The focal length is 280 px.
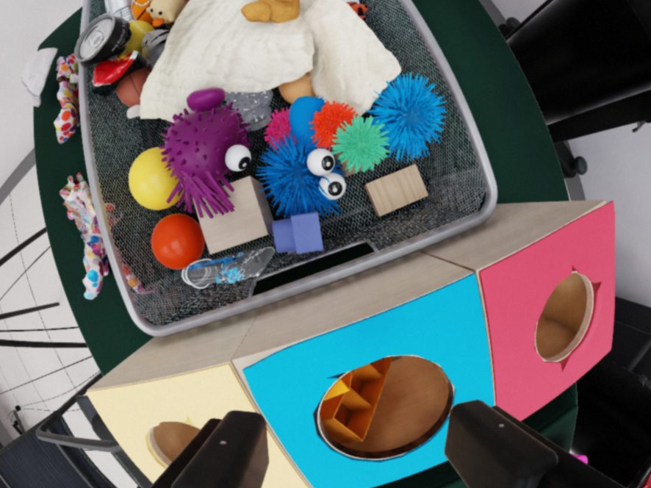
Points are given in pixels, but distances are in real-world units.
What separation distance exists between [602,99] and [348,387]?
1.892 ft

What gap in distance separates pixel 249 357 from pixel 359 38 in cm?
22.9

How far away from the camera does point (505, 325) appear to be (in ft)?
0.42

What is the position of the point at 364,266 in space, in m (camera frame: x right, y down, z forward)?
(0.027, 0.016, 0.198)

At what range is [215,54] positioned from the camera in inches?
7.46

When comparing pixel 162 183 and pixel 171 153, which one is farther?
pixel 162 183

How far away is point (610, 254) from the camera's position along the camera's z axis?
12.7cm

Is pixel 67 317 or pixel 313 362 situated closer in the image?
pixel 313 362

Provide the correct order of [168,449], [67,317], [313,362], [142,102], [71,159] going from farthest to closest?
[67,317] > [71,159] > [142,102] > [168,449] > [313,362]

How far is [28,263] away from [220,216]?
1793 millimetres

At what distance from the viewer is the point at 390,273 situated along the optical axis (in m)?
0.18

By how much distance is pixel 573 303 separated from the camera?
0.18 meters

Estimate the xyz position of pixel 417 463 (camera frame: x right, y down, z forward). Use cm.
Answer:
(5.9, 14.1, 13.7)

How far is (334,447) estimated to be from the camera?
5.36 inches

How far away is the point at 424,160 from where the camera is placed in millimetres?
269

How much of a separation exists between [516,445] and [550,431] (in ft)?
1.84

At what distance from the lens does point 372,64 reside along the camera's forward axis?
18.2 centimetres

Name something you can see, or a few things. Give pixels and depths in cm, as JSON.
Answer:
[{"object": "mesh bin", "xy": [290, 290], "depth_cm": 19.8}, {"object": "purple spiky toy", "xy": [198, 159], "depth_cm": 18.6}, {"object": "green spiky ball", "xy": [363, 148], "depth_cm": 19.0}, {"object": "purple blue block", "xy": [307, 240], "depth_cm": 21.1}, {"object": "blue spiky toy", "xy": [306, 186], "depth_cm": 21.3}]
